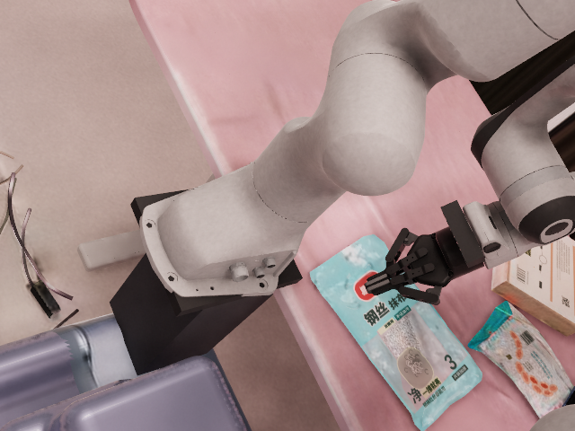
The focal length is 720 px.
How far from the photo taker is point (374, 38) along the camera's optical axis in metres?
0.750

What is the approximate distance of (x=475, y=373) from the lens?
3.658 ft

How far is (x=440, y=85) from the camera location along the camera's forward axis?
59.17 inches

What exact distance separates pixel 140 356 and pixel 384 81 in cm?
69.5

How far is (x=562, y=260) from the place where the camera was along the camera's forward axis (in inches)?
52.43

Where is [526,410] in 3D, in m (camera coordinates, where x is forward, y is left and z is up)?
(1.145, -0.383, -0.313)

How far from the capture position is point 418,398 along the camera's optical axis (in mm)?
1036

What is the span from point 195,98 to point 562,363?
0.775 metres

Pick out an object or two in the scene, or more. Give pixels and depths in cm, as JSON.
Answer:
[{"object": "light blue packet", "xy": [382, 321], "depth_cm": 107.5}]

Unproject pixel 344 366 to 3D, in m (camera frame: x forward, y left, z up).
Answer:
(1.012, -0.081, -0.214)

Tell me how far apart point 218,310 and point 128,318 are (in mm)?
228

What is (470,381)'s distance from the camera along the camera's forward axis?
1.105 meters

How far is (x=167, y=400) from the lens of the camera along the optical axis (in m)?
0.826

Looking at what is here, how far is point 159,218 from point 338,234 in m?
0.313

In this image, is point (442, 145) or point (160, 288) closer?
point (160, 288)

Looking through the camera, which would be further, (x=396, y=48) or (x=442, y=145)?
(x=442, y=145)

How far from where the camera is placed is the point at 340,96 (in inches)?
28.32

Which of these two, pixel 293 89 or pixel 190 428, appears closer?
pixel 190 428
